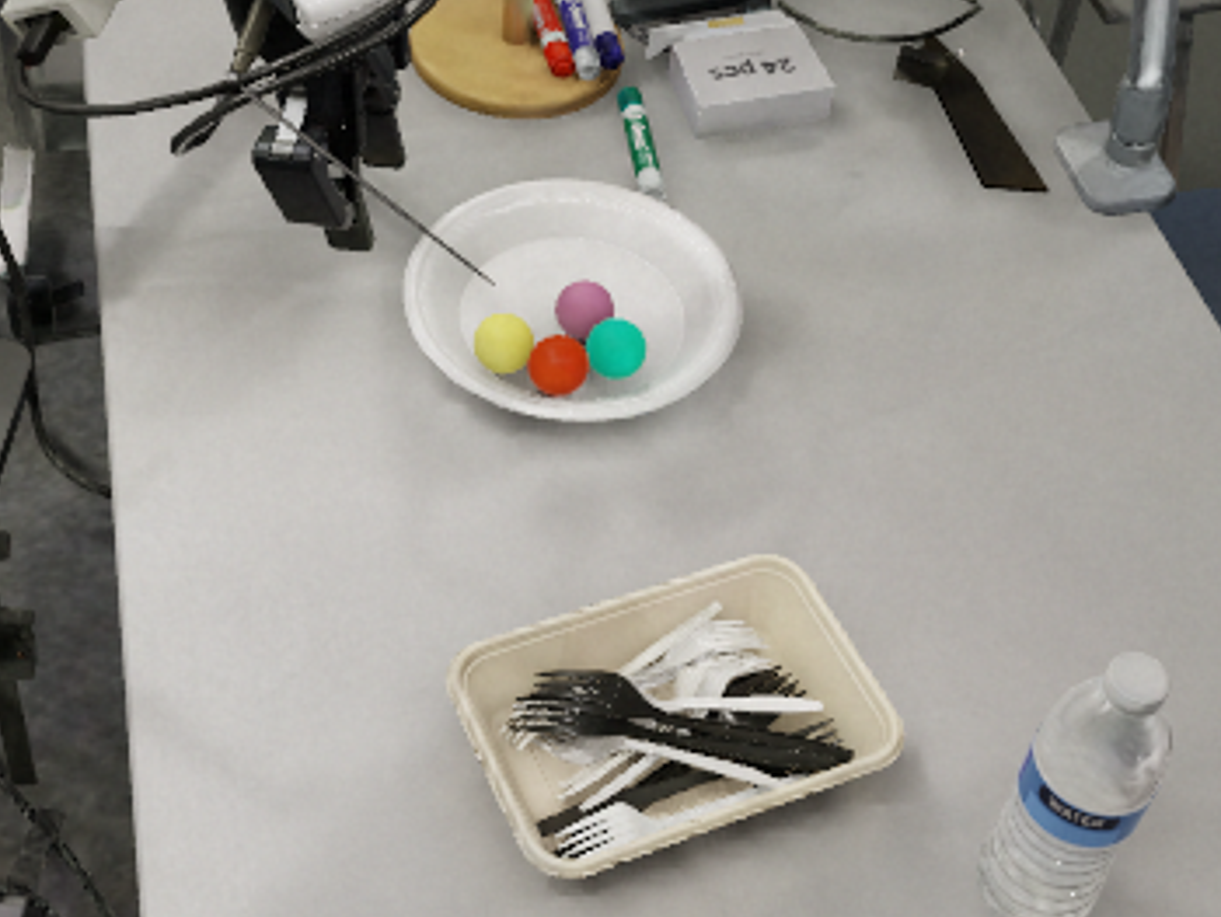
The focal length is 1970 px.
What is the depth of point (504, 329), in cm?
126.1
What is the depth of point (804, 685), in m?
1.122
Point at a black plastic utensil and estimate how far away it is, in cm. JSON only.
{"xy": [647, 793], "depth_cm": 105.7}
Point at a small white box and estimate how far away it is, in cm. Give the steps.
Location: (713, 88)
Edges: (674, 83), (819, 61)
Size in the image = √((819 − 674)² + (83 − 61)²) = 147 px
Real size ≈ 11.5 cm
Depth = focal length × real size ÷ size in the image = 1970 × 11.5 ÷ 147 = 154.1 cm
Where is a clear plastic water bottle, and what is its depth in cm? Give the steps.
Location: (1048, 883)
Edges: (1015, 782), (1129, 839)
Size in the image = √((1129 − 1015)² + (839 − 782)²) = 127 px
Real size ≈ 6.0 cm
Depth = focal length × real size ÷ size in the image = 1970 × 6.0 ÷ 127 = 93.1 cm
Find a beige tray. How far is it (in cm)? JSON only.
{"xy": [765, 577], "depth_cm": 113.7}
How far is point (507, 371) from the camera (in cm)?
127.1
